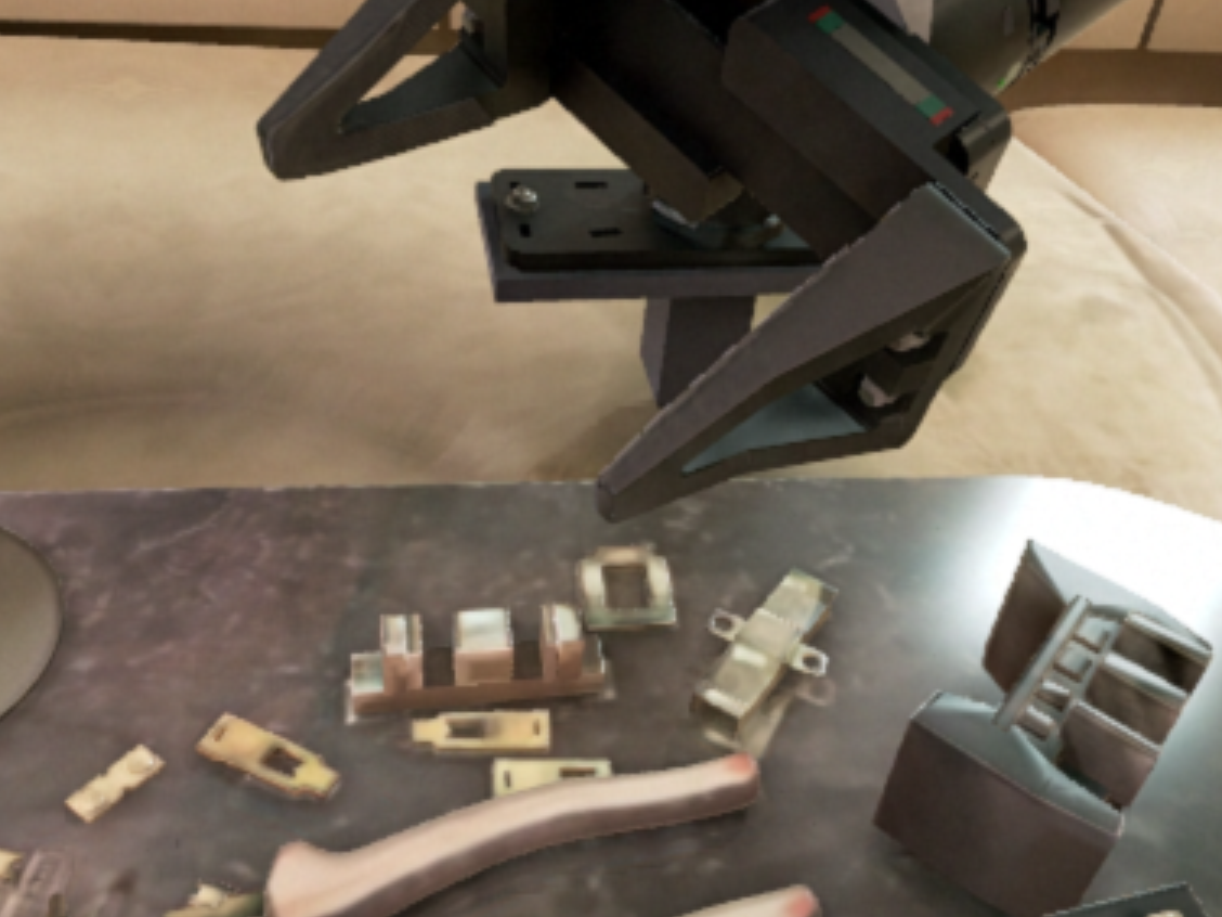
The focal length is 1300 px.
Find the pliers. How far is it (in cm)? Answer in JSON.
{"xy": [515, 824], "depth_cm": 34.9}
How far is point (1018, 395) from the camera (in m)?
0.71
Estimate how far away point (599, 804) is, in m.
0.36
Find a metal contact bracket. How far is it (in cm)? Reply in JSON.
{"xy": [771, 642], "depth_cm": 40.9}
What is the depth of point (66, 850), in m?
0.34
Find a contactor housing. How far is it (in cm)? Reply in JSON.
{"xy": [1035, 801], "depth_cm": 32.4}
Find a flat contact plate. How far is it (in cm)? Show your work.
Location: (242, 736)
Edges: (209, 731), (333, 786)
Size in pixels = √((333 - 209)² + (786 - 731)²) = 136 px
Real size ≈ 4.0 cm
Depth = focal length × real size / size in pixels = 1300 × 4.0 / 136 = 38.2 cm
